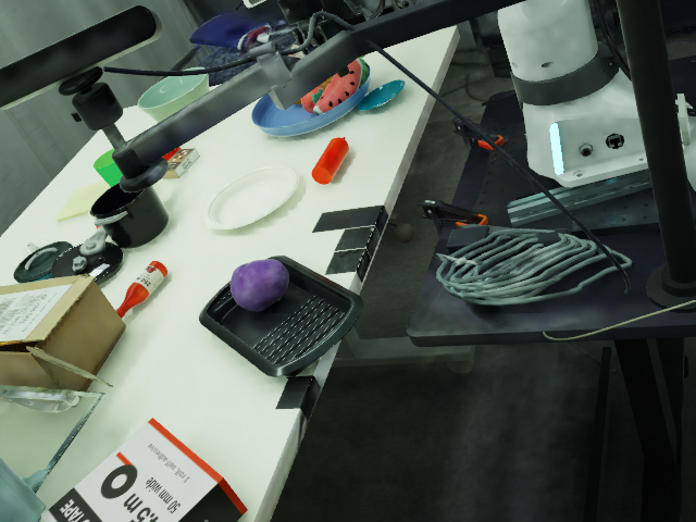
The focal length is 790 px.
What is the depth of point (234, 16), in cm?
235.7
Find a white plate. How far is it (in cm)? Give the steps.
Position in the image: (255, 185)
Edges: (203, 220), (297, 173)
Span in the image = sqrt((297 - 203)^2 + (220 - 173)^2) = 105 px
Actual span ≈ 17.7 cm
Distance from the camera = focal length * actual span / span in the image = 790 * 17.7 / 105 = 133.2 cm
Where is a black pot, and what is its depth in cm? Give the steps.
Position in the image: (146, 223)
Edges: (109, 235), (155, 189)
Span in the image = sqrt((155 - 109)^2 + (235 - 189)^2) = 65 px
Actual span ≈ 11.2 cm
Distance from the camera = focal length * actual span / span in the image = 790 * 11.2 / 65 = 136.1 cm
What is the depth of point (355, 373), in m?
2.094
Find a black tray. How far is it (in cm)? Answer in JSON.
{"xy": [314, 312], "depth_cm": 104.4}
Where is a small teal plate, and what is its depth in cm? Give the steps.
Position in the image: (381, 92)
Edges: (357, 107), (404, 84)
Span in the image = sqrt((404 - 357)^2 + (107 - 84)^2) = 52 px
Actual span ≈ 9.6 cm
Distance from the camera = focal length * actual span / span in the image = 790 * 9.6 / 52 = 145.8 cm
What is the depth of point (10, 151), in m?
2.018
